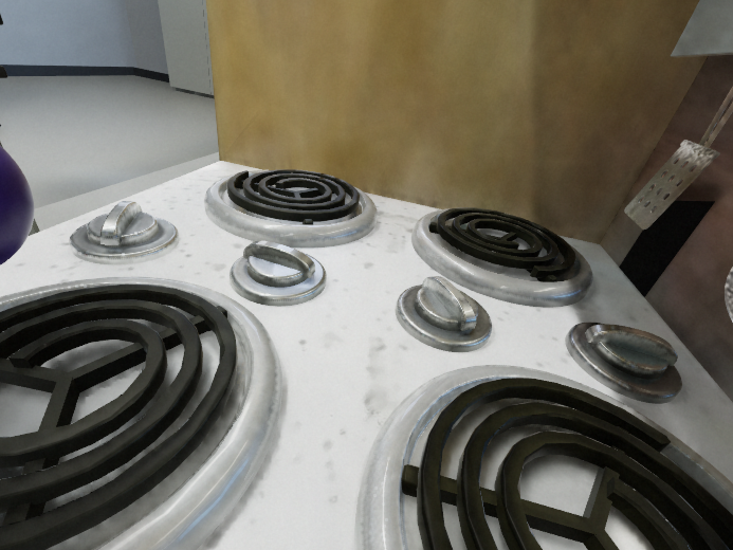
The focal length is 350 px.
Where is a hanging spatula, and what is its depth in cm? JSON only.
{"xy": [685, 153], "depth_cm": 16.3}
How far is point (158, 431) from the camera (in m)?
0.101
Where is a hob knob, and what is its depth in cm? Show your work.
Location: (447, 315)
Endpoints: (417, 291), (475, 320)
Apparent size = √((475 − 417)² + (320 − 291)²) = 65 px
Real size ≈ 3.4 cm
Depth = focal length × real size ÷ apparent size = 350 × 3.4 ÷ 65 = 18.3 cm
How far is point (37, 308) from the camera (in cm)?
12.9
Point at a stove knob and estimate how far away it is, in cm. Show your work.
Location: (129, 231)
Endpoints: (92, 242), (149, 213)
Apparent size = √((149 − 92)² + (242 − 213)²) = 64 px
Real size ≈ 3.5 cm
Depth = focal length × real size ÷ apparent size = 350 × 3.5 ÷ 64 = 19.1 cm
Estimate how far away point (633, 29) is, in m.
0.246
